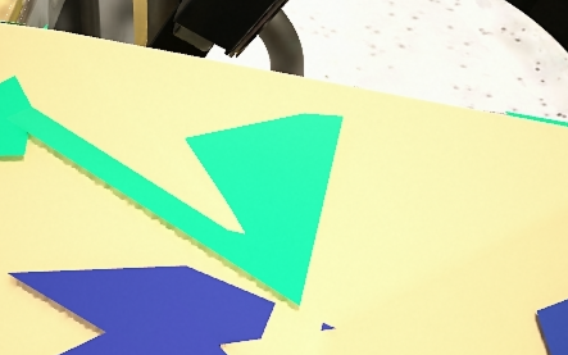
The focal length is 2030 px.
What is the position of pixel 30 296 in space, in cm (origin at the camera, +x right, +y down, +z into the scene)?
(-4.3, 2.0, 33.9)

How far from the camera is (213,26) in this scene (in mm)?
811

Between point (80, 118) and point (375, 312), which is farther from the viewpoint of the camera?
point (80, 118)

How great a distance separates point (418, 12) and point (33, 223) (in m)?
1.063

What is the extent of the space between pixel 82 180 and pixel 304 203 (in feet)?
0.133

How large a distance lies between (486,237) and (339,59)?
97.8 centimetres

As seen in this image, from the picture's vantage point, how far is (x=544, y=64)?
1360mm

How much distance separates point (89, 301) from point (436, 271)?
0.068 m

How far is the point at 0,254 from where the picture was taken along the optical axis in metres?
0.346

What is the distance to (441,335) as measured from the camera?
0.360 metres

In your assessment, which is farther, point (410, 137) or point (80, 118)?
point (410, 137)

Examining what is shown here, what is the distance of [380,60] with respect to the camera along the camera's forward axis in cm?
136.0

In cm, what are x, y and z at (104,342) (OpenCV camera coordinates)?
(-2.9, 2.7, 33.0)

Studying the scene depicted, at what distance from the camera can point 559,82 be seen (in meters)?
1.347

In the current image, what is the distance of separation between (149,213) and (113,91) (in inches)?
1.32

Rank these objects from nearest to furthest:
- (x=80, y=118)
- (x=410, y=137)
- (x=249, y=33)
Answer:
(x=80, y=118), (x=410, y=137), (x=249, y=33)

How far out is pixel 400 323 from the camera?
352mm

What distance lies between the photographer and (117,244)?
348 mm

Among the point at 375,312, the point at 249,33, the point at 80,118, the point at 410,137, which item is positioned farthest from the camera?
the point at 249,33

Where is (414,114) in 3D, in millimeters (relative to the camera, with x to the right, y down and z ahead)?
(27, -13, 422)

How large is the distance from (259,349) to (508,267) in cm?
7.3

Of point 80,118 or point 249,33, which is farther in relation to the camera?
point 249,33

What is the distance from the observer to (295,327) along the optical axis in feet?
1.100
